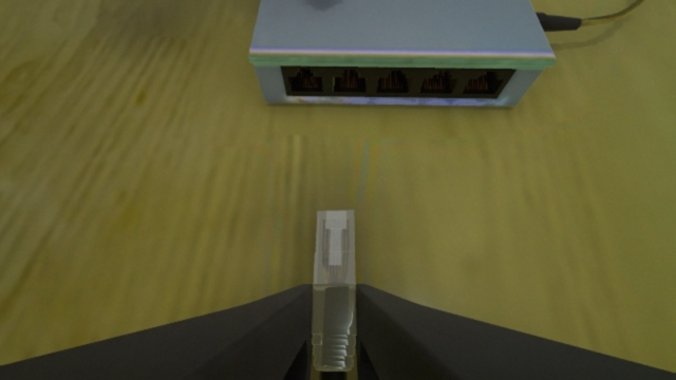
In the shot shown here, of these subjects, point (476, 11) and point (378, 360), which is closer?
point (378, 360)

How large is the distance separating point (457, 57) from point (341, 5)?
4.5 centimetres

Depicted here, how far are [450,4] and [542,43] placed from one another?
0.034m

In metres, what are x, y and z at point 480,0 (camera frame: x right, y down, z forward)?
(0.052, -0.069, 0.104)

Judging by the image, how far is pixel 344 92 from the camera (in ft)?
0.354

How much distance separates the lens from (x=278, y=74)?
0.330 feet

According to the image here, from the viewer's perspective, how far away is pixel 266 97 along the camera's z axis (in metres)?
0.111

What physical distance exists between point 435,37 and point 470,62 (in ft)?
0.048

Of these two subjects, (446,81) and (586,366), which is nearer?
(586,366)

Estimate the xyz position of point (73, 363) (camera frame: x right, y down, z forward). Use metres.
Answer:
(-0.018, 0.012, 0.019)

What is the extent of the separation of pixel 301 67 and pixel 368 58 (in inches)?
0.90

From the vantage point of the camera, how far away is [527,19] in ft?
0.327

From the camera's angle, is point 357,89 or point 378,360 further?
point 357,89

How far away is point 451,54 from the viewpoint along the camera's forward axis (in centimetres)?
9.2

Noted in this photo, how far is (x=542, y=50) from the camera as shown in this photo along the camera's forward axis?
0.093m

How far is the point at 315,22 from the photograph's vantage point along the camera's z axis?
9.9 centimetres

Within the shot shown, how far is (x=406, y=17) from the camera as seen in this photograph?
0.329ft
